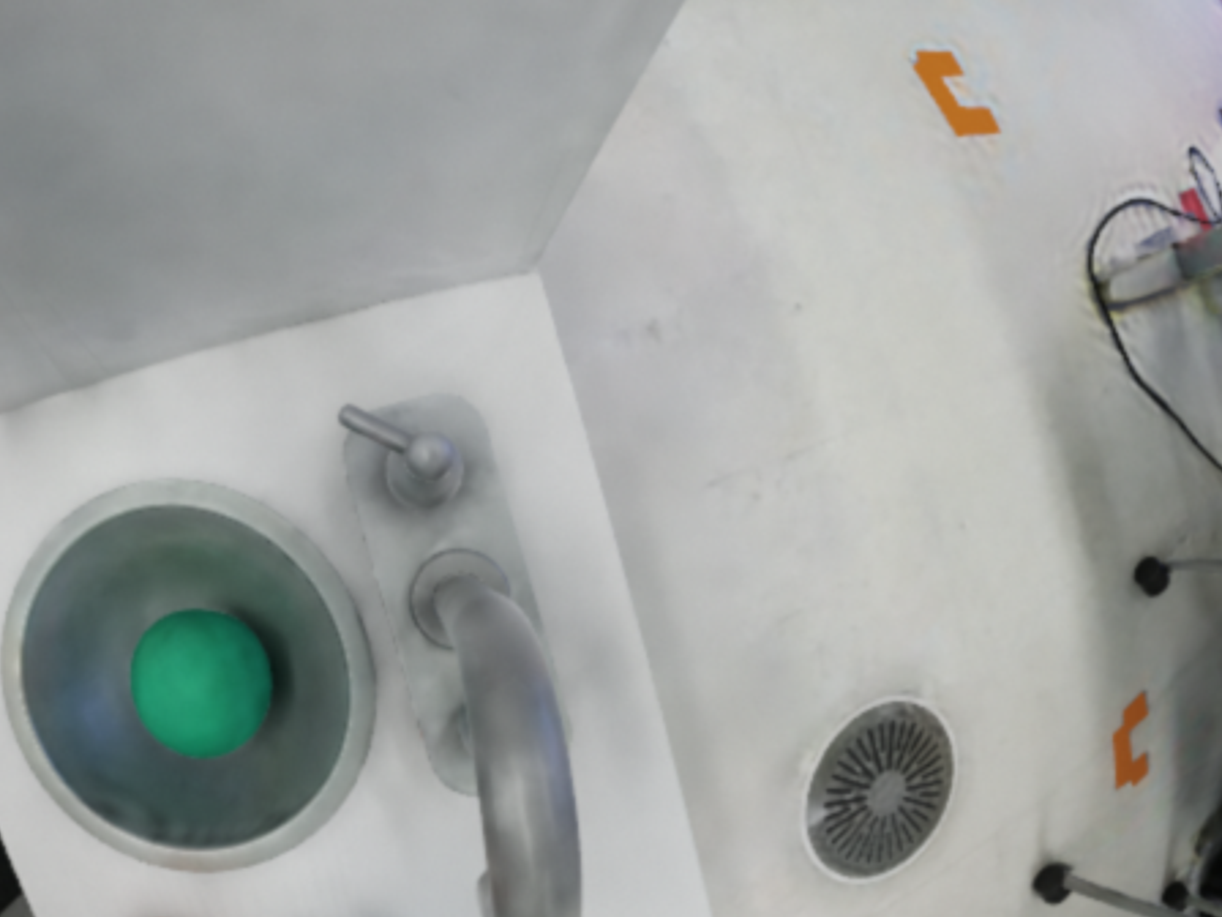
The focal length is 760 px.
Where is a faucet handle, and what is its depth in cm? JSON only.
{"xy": [410, 478], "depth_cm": 25.2}
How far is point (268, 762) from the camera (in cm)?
31.8
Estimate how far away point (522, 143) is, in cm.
19.7
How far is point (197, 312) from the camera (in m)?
0.248
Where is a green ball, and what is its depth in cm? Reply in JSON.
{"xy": [219, 710], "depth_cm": 28.1}
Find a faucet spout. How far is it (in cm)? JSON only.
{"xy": [508, 795], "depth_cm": 13.6}
